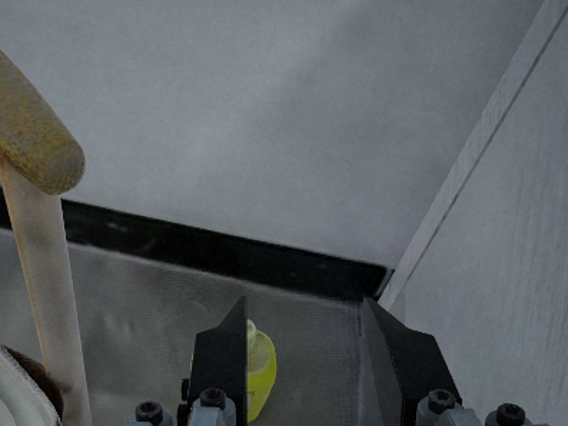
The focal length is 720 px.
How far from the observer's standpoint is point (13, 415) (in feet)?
1.508

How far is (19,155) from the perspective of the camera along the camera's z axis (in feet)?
0.958

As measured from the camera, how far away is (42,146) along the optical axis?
0.288m

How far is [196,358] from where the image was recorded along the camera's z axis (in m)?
0.165

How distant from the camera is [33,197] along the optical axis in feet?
1.095

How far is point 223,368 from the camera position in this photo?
162 millimetres

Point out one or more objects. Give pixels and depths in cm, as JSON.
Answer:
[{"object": "wooden chair", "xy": [19, 117], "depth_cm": 30.1}]

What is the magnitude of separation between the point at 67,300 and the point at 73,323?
0.032 meters

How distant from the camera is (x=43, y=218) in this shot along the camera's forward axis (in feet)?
1.139

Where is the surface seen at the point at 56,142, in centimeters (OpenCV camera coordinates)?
(-9.3, -2.9, 29.0)

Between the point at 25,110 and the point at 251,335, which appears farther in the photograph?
the point at 251,335

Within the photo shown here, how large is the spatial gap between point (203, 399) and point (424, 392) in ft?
0.157

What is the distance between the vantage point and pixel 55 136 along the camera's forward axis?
293 millimetres

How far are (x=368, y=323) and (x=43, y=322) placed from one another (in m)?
0.286

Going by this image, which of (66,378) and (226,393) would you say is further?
(66,378)

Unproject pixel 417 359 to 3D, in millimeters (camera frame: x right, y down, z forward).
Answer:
(31, 34, 168)

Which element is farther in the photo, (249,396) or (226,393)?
(249,396)

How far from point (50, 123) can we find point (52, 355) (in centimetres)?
21.4
